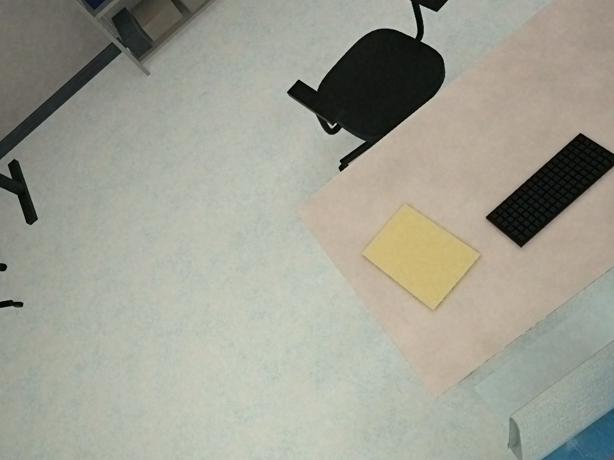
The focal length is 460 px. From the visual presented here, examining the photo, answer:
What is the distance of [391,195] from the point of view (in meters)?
1.484

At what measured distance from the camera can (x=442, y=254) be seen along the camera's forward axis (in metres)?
1.352

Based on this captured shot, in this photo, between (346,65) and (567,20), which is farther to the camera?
(346,65)

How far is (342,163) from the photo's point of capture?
233.7 centimetres

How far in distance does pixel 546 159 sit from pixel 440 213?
337 mm

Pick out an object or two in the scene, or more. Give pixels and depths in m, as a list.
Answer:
- computer keyboard (570, 161): 1.312 m

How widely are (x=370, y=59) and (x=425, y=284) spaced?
1127 millimetres

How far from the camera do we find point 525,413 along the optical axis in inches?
42.45

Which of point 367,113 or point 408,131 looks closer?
point 408,131

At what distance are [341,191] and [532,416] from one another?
84.8cm

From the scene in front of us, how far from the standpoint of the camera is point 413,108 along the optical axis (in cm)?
184.8

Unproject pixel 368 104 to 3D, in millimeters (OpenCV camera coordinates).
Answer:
(263, -529, 1932)

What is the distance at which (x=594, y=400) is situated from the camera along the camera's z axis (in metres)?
1.066

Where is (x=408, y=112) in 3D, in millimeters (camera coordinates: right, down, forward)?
(409, -474, 1851)

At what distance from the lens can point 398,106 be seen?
73.83 inches

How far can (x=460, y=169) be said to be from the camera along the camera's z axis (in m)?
1.432

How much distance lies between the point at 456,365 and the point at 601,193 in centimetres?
61.6

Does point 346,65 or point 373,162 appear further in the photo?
point 346,65
